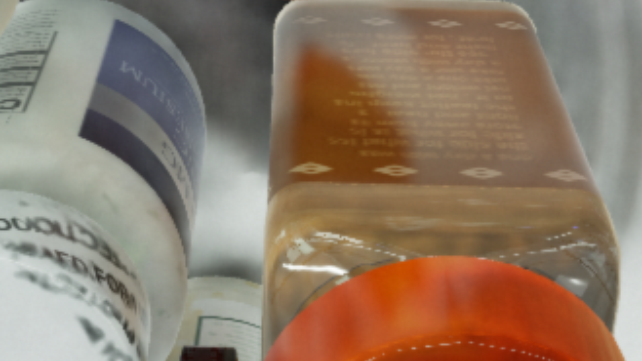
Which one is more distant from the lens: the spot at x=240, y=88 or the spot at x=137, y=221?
spot at x=240, y=88
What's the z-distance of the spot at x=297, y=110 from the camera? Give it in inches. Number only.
7.6
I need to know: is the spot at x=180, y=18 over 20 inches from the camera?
Nope.
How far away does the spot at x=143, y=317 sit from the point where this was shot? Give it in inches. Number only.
7.3
